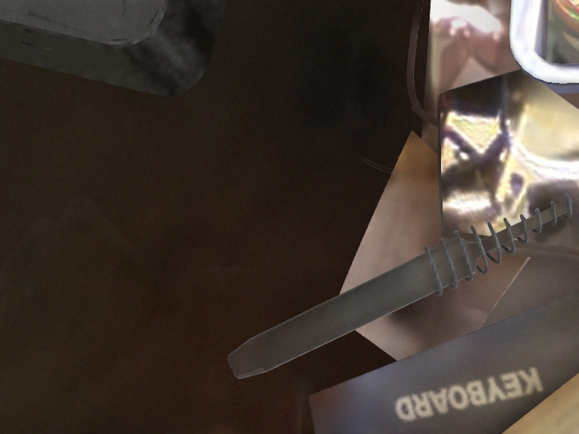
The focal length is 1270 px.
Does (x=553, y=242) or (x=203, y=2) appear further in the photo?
(x=203, y=2)

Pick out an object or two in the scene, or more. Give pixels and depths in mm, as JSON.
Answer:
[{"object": "grey tapered rod", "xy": [418, 277], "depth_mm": 546}, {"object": "tape roll", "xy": [565, 11], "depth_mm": 594}]

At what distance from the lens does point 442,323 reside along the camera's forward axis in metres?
0.603

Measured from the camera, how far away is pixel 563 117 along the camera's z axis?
57.0 centimetres

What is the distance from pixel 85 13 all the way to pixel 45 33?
0.152ft

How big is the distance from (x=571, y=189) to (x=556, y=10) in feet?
0.318

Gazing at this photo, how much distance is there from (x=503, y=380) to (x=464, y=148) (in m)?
0.106

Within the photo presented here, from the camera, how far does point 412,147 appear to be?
620 mm

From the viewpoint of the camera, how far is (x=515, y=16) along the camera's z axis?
1.832 ft

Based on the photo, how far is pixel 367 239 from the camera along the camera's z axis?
2.021 ft

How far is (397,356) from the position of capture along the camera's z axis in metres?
0.604

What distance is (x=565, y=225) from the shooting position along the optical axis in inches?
22.11

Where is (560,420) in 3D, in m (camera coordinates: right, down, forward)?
(0.114, 0.086, 0.532)

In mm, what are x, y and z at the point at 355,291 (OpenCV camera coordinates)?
(29, 33, 549)

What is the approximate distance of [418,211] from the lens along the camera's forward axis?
0.614 m

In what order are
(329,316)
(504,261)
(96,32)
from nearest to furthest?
1. (329,316)
2. (504,261)
3. (96,32)

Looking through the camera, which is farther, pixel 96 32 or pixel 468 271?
pixel 96 32

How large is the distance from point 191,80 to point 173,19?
143 millimetres
